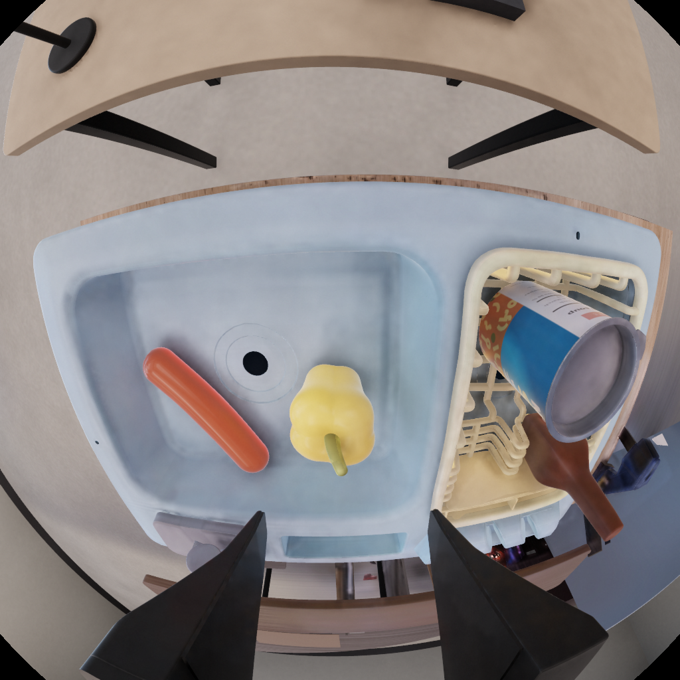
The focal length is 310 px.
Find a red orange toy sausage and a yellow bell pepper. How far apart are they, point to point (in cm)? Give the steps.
Red orange toy sausage: at (233, 427), depth ≈ 19.4 cm
Yellow bell pepper: at (329, 428), depth ≈ 15.2 cm
Difference across the image ≈ 6.8 cm
Depth difference = 19.4 − 15.2 = 4.2 cm
Total distance = √(difference across the image² + depth difference²) = √(6.8² + 4.2²) = 8.0 cm
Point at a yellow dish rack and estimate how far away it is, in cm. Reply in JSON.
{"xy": [491, 485], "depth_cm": 18.7}
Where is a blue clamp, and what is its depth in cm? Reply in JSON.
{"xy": [639, 470], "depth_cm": 22.3}
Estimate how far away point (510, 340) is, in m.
0.15
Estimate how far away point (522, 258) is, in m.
0.11
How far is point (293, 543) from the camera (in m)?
0.22
